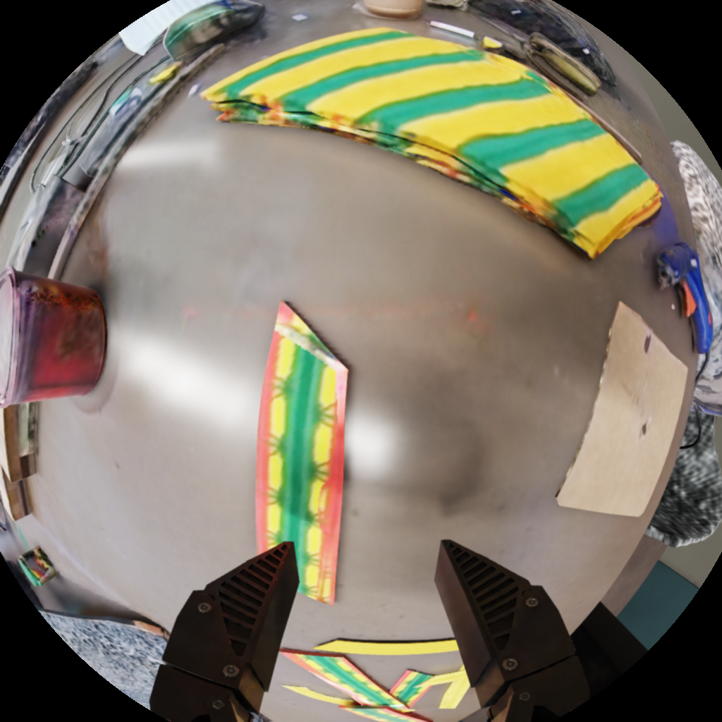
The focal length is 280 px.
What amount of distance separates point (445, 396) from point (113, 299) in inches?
9.48

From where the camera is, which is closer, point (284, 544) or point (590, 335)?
point (284, 544)

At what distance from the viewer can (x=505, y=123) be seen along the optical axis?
12.1 centimetres

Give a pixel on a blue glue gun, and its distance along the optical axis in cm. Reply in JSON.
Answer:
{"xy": [666, 280], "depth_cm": 13.1}

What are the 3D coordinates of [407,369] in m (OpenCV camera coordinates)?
(0.025, 0.004, 0.150)

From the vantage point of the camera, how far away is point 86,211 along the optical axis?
0.144 meters

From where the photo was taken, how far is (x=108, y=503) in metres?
0.152

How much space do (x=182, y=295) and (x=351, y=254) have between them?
0.109 meters

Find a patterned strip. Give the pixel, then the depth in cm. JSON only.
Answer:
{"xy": [302, 361], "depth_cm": 14.4}

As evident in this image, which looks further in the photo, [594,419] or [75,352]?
[594,419]

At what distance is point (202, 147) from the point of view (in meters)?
0.148

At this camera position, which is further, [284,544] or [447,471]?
[447,471]

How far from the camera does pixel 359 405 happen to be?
0.492ft

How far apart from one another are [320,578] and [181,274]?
218mm

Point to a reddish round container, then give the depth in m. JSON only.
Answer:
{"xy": [46, 341], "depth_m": 0.092}

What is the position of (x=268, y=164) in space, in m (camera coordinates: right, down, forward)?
(-0.062, -0.130, 0.148)

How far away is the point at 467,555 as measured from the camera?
0.301ft

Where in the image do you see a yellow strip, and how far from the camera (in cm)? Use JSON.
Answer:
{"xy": [431, 648], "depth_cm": 14.8}

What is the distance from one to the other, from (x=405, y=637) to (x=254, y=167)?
0.378 meters

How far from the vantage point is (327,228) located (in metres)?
0.149

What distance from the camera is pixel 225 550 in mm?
151
